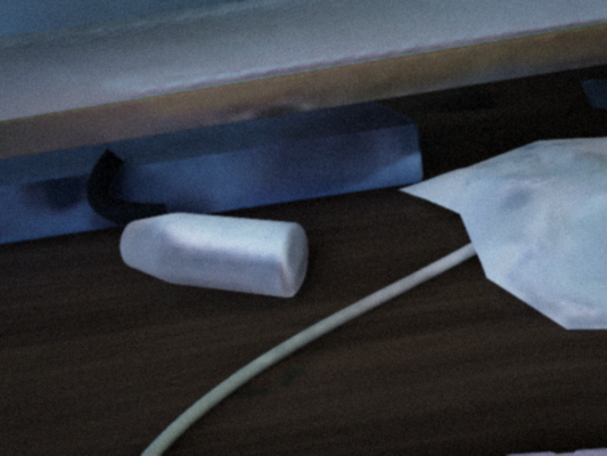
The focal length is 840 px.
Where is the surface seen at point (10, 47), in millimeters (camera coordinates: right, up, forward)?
(-118, 73, 340)

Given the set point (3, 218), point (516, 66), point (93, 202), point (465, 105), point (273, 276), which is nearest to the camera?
point (516, 66)

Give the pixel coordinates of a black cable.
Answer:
(99, 190)

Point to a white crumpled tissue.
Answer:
(568, 216)

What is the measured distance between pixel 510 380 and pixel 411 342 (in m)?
0.037

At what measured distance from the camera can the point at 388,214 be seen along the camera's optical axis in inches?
13.70

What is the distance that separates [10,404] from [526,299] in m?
0.182

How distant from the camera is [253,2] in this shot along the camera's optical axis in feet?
1.098

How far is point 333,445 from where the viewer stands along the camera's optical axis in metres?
0.253

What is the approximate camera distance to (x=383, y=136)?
0.348 m

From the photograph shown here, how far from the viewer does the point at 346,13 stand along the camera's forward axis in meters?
0.308

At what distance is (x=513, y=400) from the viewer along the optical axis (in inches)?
10.04

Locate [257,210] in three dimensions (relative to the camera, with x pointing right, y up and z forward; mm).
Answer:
(-20, 8, 368)

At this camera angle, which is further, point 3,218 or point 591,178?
point 3,218

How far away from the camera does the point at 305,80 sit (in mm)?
274

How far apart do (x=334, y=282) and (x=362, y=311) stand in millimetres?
25

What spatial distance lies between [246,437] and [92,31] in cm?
17.7

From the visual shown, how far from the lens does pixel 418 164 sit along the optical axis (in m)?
0.356

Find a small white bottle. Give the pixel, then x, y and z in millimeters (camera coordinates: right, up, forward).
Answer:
(170, 252), at (-50, -9, 315)

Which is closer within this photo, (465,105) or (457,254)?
(457,254)

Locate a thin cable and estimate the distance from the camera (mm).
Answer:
(444,265), 307 mm
